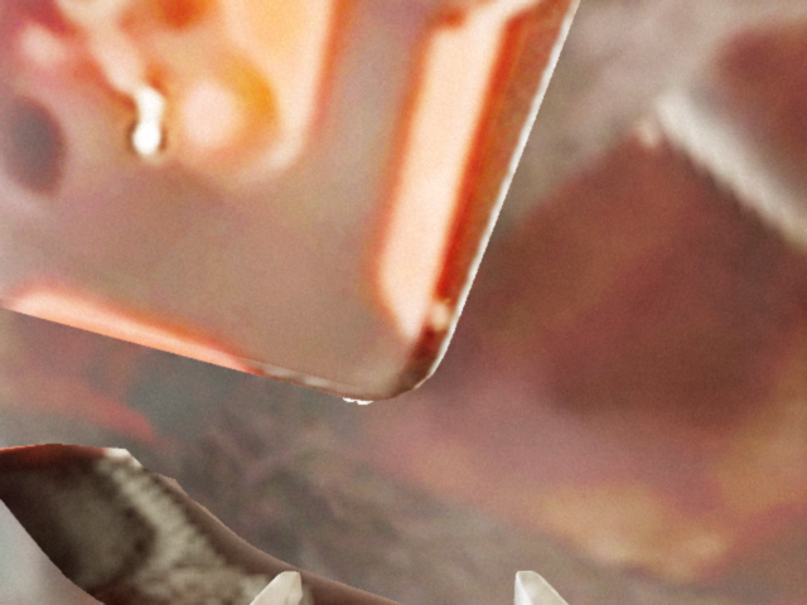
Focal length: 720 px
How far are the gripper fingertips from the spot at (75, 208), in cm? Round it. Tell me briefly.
8 cm in a straight line.
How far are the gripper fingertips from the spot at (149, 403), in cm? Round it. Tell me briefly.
8 cm in a straight line.
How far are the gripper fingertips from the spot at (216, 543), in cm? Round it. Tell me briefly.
3 cm in a straight line.
